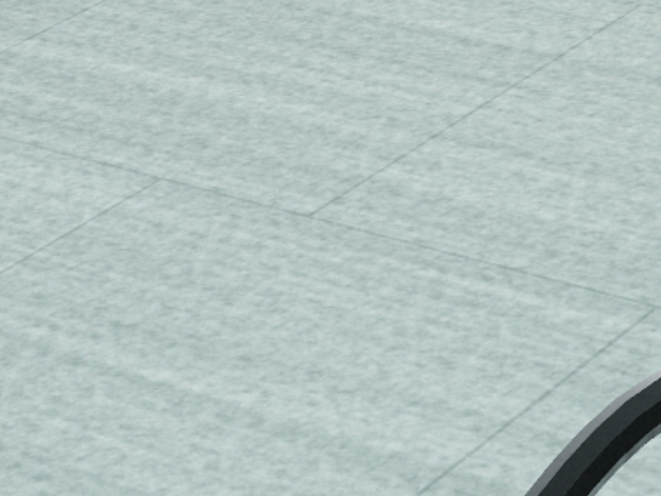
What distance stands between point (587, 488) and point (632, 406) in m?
0.011

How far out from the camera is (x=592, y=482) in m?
0.289

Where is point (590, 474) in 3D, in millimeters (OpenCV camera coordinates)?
(28, 25, 289)

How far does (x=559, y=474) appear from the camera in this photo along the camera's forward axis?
288 millimetres

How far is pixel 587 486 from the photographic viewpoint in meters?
0.289

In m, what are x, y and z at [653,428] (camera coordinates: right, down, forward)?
(0.036, 0.020, 0.293)

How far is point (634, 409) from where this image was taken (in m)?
0.293

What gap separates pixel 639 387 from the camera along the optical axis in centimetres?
29.6

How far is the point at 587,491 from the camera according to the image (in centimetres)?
28.9

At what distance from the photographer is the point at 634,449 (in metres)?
0.293

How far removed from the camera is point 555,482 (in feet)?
0.944

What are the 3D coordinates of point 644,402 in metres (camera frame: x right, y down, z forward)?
(0.035, 0.017, 0.294)

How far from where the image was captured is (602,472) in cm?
29.0
